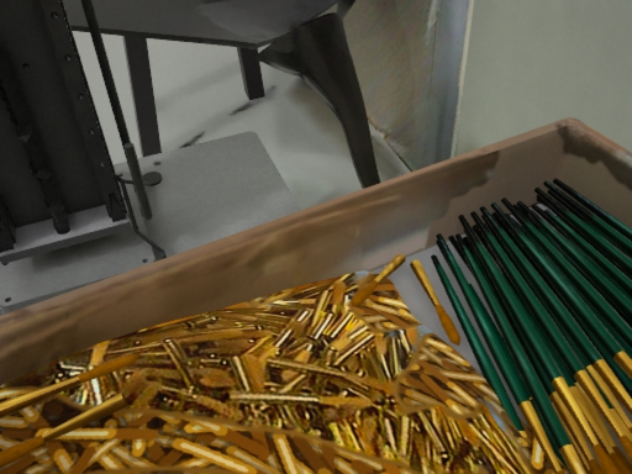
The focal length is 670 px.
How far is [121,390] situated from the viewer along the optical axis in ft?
1.004

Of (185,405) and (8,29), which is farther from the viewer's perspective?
(8,29)

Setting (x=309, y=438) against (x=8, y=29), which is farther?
(x=8, y=29)

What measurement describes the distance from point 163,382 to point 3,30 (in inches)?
17.52

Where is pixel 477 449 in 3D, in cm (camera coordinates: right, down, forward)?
(7.3, 9.6, 30.0)

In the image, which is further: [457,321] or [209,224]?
[209,224]

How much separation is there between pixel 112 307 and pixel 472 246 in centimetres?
21.8

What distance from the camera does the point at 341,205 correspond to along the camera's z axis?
1.226ft

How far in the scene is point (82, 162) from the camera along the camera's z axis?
71.6cm

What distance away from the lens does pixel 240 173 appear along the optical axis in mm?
885

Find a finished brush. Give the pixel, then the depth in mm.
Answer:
[611,468], 293 mm

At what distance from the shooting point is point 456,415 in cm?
31.3

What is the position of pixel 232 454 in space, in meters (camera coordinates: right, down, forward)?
(-0.034, 0.089, 0.272)

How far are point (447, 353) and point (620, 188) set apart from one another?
0.166m

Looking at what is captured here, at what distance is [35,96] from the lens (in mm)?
653

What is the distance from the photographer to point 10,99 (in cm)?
61.3

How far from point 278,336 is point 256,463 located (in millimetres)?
80

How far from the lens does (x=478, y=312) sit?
1.215 ft
